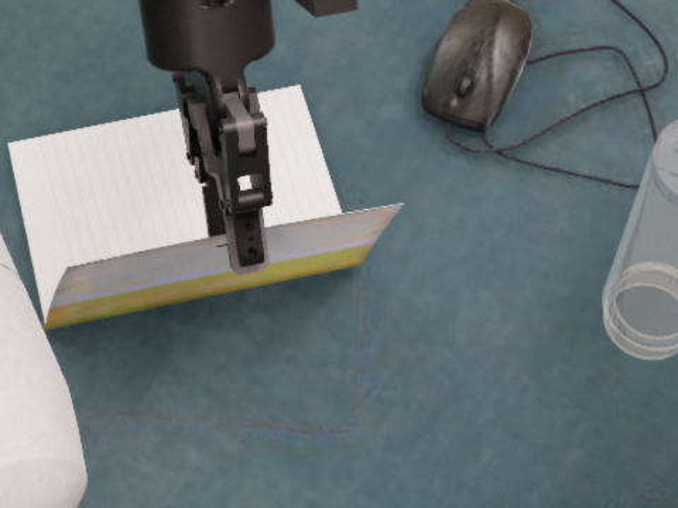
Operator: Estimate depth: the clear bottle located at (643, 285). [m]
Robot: 1.68
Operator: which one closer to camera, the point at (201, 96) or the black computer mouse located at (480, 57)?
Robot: point at (201, 96)
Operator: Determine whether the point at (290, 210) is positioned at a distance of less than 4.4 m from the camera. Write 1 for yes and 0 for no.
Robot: 1
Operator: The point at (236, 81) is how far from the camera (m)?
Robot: 1.54
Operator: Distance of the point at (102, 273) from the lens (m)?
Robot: 1.63
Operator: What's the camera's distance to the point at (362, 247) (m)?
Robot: 1.73
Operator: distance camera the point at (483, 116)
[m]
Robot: 1.82
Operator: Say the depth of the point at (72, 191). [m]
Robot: 1.78
